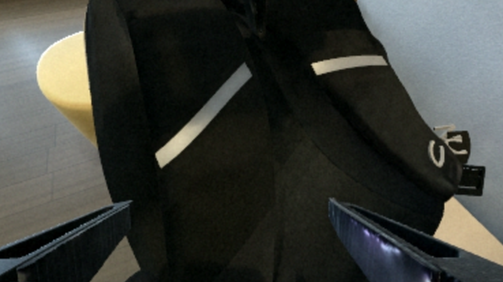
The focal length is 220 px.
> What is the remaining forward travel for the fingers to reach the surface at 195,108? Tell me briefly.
3.7 cm or so.
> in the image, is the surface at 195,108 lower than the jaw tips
No.
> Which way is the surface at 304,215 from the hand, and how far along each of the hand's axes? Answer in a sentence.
Move the gripper 5.5 cm right, 3.5 cm down and 7.3 cm forward.
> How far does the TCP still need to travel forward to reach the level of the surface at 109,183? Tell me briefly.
About 9.8 cm along the axis.
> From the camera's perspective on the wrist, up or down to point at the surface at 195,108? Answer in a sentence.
The answer is up.
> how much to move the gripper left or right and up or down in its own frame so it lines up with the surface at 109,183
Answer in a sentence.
The in-plane displacement from the gripper axis to the surface at 109,183 amounts to 11.6 cm left and 1.5 cm down.
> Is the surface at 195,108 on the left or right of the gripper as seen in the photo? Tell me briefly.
Left, judging by the image.
